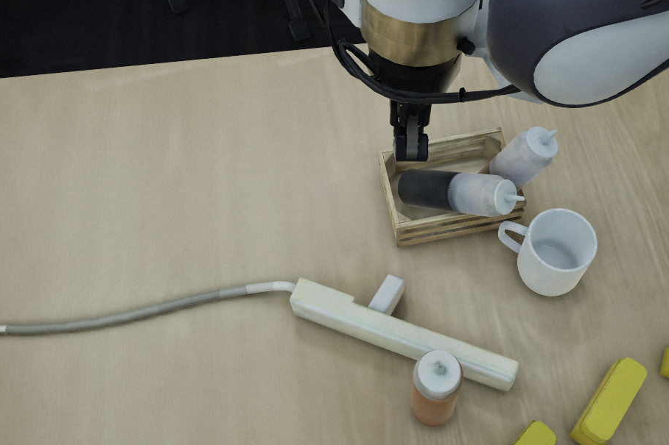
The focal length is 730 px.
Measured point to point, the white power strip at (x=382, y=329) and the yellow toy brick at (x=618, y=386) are 25.4 cm apart.
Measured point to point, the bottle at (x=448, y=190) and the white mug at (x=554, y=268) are 14.7 cm apart.
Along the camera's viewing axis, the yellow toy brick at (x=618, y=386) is 76.4 cm out.
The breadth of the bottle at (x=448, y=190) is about 4.7 cm.
